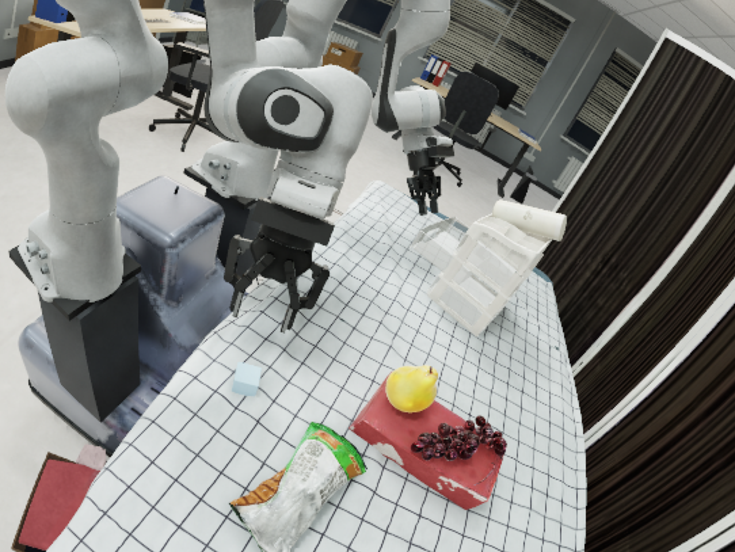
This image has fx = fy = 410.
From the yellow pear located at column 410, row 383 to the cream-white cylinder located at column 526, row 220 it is 523 millimeters.
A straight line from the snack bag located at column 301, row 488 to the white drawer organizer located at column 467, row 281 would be 758 millimeters long.
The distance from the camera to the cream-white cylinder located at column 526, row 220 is 882 millimeters.
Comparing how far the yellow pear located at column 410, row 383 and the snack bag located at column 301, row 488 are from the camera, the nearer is the snack bag.
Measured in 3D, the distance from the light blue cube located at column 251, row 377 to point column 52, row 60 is 480 millimeters.
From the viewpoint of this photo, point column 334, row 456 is 502 millimeters away.
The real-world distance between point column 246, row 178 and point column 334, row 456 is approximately 672 millimeters.
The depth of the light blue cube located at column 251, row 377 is 554 millimeters.
